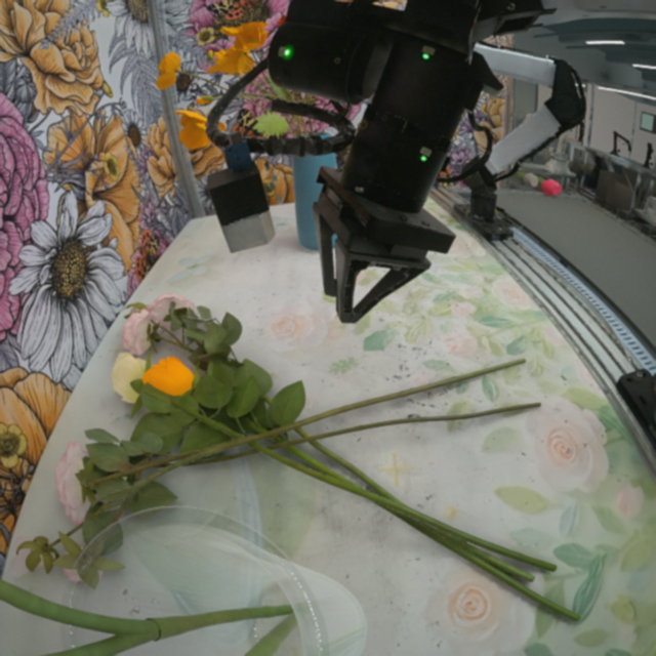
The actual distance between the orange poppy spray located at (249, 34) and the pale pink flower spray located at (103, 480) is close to 56 centimetres.
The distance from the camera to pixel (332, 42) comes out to 14 centimetres.
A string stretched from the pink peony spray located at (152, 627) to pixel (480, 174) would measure 78 centimetres.
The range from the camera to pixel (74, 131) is 38 centimetres.
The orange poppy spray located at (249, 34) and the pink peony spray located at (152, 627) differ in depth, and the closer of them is the pink peony spray.
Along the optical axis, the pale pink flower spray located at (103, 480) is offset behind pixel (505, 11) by 12 centimetres.
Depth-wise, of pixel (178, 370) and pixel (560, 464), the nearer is pixel (560, 464).
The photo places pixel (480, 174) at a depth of 60 centimetres.
